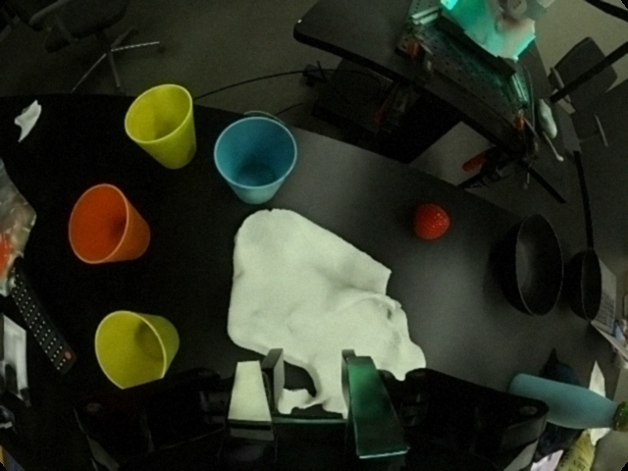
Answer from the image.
(1) Estimate the distance from the camera to the yellow cup @ (159, 136). I need it in inches. Return JSON.
Solution: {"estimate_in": 11.5}
(2) Of point (169, 405) and the orange cup @ (119, 229), which has the smaller depth? Return JSON.
Solution: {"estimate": "point (169, 405)"}
(3) How much distance lies between point (219, 81) and the orange cup @ (119, 229), point to point in inches? Return JSON.
Solution: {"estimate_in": 46.2}
(4) Point (436, 119) and the blue cup @ (245, 162): which one is nearer to the camera? Return JSON.
Solution: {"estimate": "blue cup @ (245, 162)"}
(5) How far from the camera would you say the black remote control @ (53, 342) is in inches? Return JSON.
Solution: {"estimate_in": 8.3}
